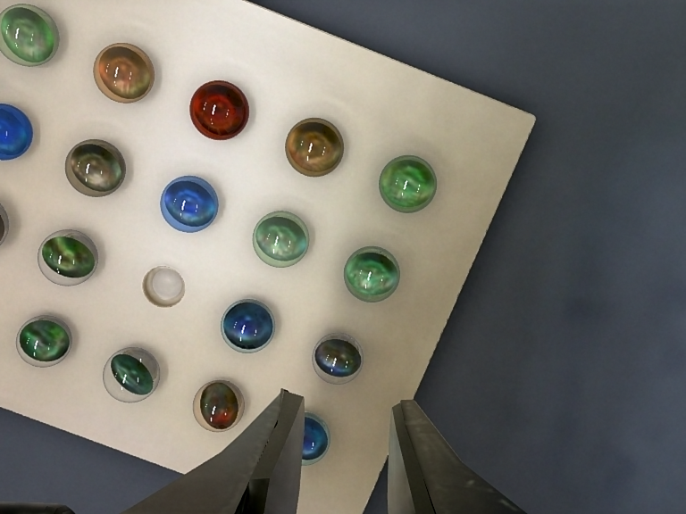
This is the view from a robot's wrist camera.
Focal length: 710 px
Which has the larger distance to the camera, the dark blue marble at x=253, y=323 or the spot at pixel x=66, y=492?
Farther: the spot at pixel x=66, y=492
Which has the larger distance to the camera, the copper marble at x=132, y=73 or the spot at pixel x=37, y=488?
Farther: the spot at pixel x=37, y=488
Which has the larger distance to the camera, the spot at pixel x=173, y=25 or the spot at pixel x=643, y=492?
Farther: the spot at pixel x=643, y=492
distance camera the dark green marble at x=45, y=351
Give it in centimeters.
Estimated at 18.0 cm.
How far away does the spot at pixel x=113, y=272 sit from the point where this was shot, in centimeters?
18.5 cm or so.
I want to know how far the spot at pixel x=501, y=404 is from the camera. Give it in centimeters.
About 19.7 cm.
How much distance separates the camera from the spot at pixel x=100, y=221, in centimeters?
18.2 cm.
